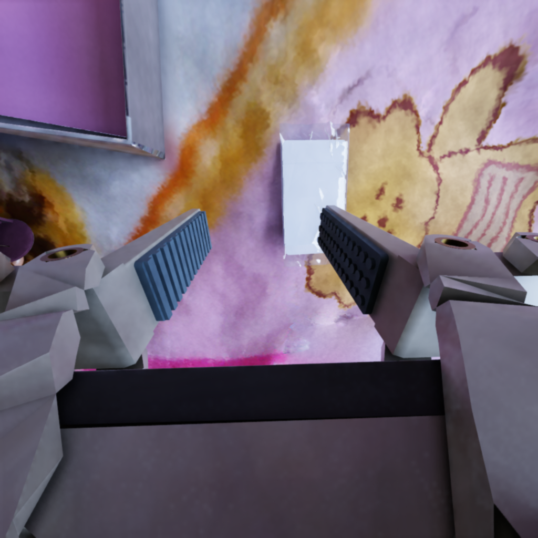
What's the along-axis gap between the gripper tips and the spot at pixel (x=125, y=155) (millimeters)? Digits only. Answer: 38
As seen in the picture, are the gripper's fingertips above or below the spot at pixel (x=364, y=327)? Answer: above
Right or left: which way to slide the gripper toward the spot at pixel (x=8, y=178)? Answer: left
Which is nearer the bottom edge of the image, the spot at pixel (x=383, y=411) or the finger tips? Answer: the spot at pixel (x=383, y=411)
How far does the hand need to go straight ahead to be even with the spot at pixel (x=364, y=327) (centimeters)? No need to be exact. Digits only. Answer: 4
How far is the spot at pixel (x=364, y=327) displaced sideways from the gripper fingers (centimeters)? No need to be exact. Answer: right 10
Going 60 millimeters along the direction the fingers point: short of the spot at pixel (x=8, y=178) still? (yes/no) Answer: no
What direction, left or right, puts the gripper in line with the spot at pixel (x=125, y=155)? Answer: left
